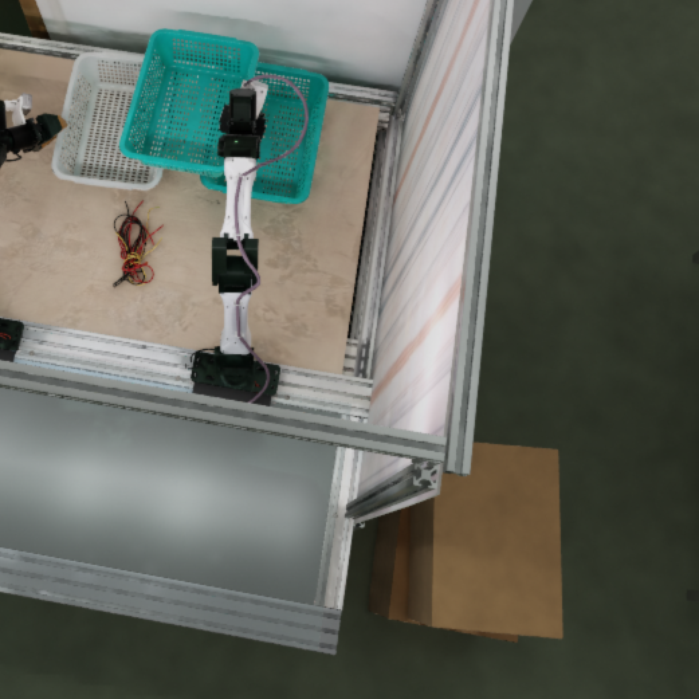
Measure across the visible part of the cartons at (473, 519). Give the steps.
Real size: about 40.6 cm
Opposite edges: (464, 633), (480, 443)
Size in pixels = sqrt((480 - 464)^2 + (633 - 443)^2) = 191 px
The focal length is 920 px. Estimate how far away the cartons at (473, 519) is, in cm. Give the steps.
Depth = focal length * real size / size in pixels = 920 * 40.6 / 191 = 195.6 cm
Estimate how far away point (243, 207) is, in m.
1.799
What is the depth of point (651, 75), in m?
3.238
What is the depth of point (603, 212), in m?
3.074
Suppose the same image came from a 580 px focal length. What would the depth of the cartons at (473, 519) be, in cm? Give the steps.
Depth = focal length * real size / size in pixels = 580 * 40.6 / 191 = 123.3 cm
